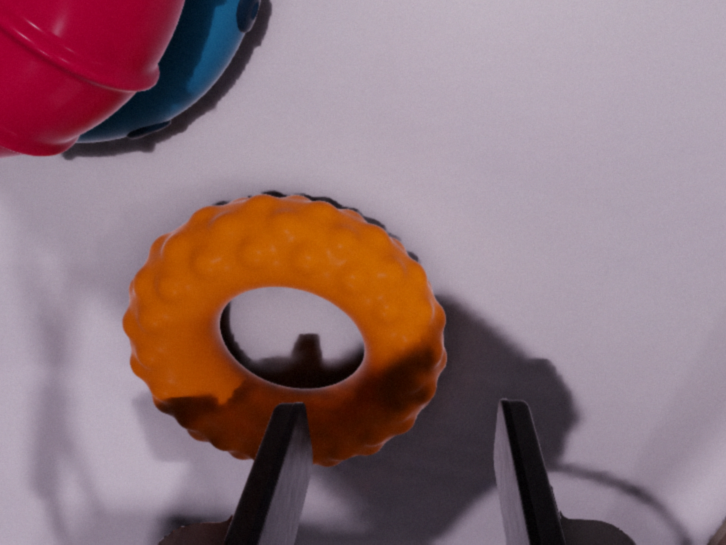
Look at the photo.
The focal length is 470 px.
Along the tool axis, the orange ring at (241, 231) sits beyond the tool tip by 18 millimetres.
To line the gripper up with the orange ring at (241, 231), it should move 37 millimetres to the left and 43 millimetres up.
The gripper's remaining advance to be level with pixel (372, 52) is 39 millimetres.
In the tool frame, the up-or-down offset from the tool line to pixel (372, 52) is 80 millimetres up.
To point right at pixel (646, 185), I need to shift 65 millimetres to the right and 47 millimetres up.
The forward offset of pixel (646, 185) from the gripper's fingertips along the gripper's pointing direction is 40 millimetres.
The TCP must translate sideways to align with pixel (372, 52), by 7 millimetres to the left.
